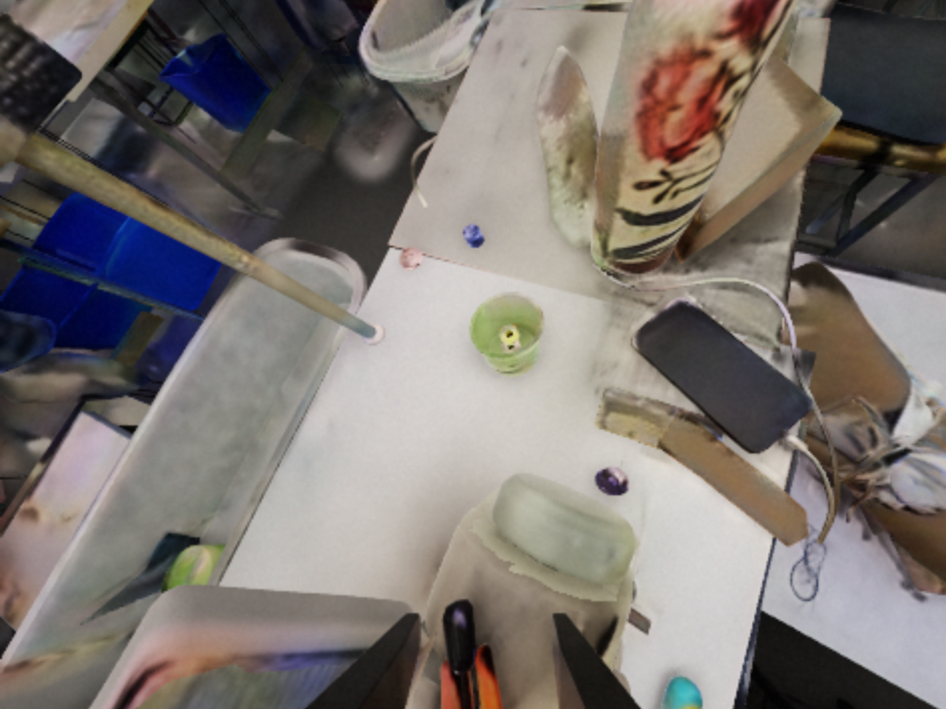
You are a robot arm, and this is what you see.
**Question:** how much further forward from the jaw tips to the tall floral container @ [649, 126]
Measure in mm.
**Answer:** The approach-axis offset between the TCP and the tall floral container @ [649, 126] is 110mm.

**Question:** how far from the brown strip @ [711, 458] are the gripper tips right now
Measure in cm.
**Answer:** The separation between the fingertips and the brown strip @ [711, 458] measures 29.9cm.

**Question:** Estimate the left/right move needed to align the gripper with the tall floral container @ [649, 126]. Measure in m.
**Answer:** For the fingers to line up with the tall floral container @ [649, 126], the hand should shift 0.099m right.

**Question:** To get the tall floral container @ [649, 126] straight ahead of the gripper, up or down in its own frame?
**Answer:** To aim directly at the tall floral container @ [649, 126], the end effector must shift, in its own frame, up.

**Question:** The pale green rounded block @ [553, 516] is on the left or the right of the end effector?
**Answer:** To center on the pale green rounded block @ [553, 516], the arm must translate right.

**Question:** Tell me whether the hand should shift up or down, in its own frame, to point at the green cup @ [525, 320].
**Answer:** To aim directly at the green cup @ [525, 320], the end effector must shift, in its own frame, up.

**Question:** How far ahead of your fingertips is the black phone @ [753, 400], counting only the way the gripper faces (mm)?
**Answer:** The forward distance from the fingertips along the gripper's pointing direction to the black phone @ [753, 400] is 215mm.

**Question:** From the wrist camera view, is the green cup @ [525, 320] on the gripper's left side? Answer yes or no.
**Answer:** No.

